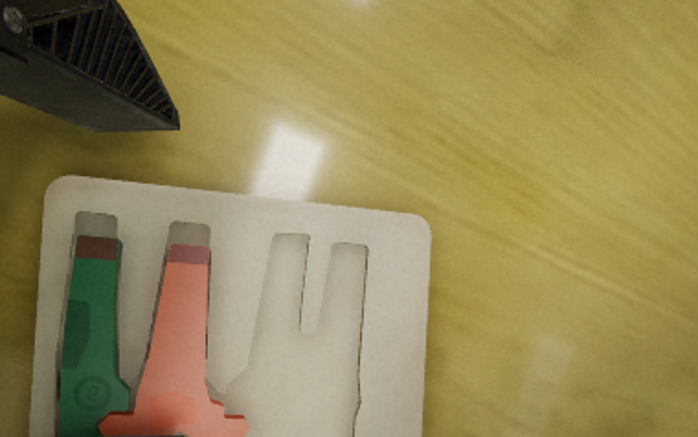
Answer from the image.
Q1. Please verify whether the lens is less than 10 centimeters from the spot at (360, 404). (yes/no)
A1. No.

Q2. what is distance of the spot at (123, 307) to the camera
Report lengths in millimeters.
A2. 204 millimeters.

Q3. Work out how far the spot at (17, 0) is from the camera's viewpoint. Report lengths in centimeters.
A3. 12.3 centimeters.

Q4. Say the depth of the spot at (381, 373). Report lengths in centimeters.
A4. 22.3 centimeters.

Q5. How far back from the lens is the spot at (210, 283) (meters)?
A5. 0.212 meters.

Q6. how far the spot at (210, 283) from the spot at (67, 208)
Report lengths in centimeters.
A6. 5.0 centimeters.

